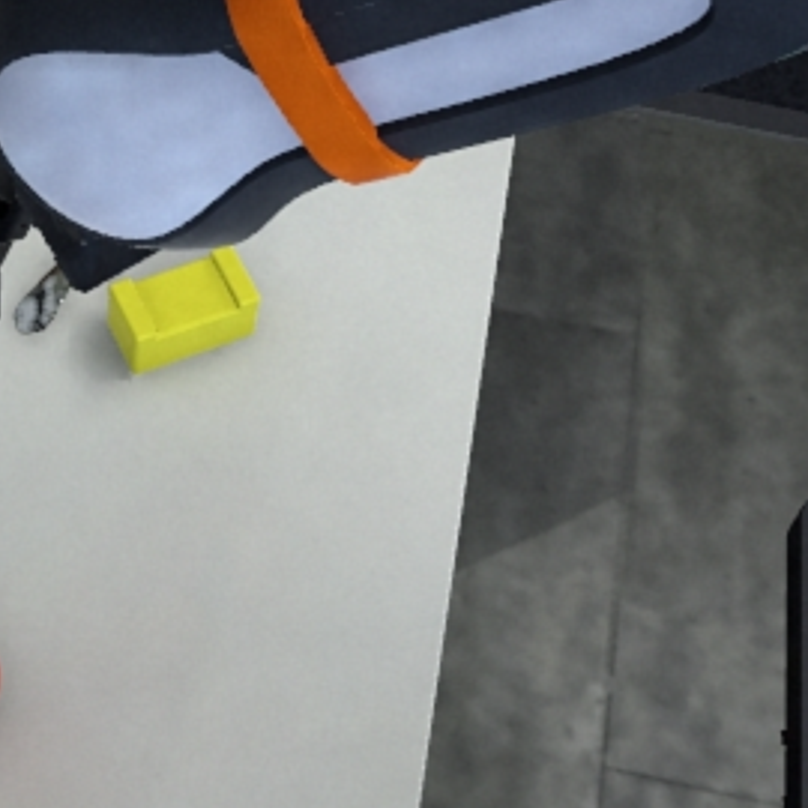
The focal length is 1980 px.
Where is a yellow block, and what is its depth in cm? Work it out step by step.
Position in the image: (160, 321)
Edges: (114, 332), (254, 285)
Apparent span = √((254 − 114)² + (332 − 285)²) = 148 px
True span ≈ 7.1 cm
Depth = focal length × true span / apparent span = 1980 × 7.1 / 148 = 95.0 cm
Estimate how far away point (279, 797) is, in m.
0.844
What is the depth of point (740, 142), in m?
2.232
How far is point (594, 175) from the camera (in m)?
2.197
